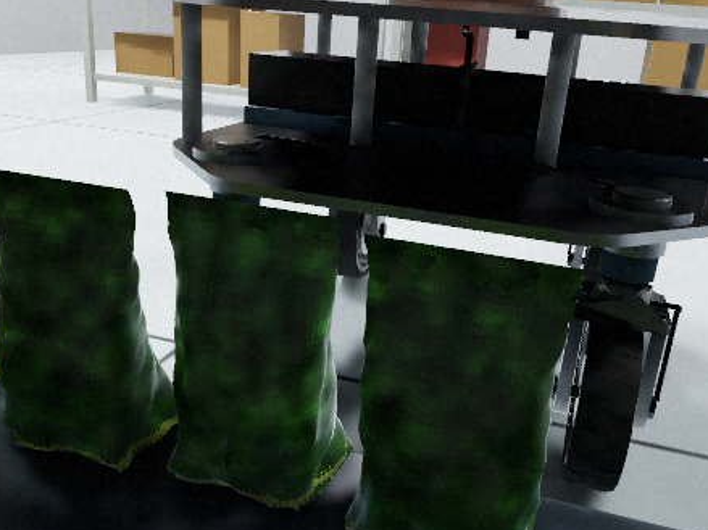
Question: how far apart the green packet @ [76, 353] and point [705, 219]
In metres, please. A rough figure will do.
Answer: Approximately 0.50m.

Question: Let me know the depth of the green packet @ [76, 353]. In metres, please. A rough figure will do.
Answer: 0.48m, roughly.

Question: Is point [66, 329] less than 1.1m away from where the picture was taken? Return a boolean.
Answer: True

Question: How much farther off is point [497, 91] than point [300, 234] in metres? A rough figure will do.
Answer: 0.35m.

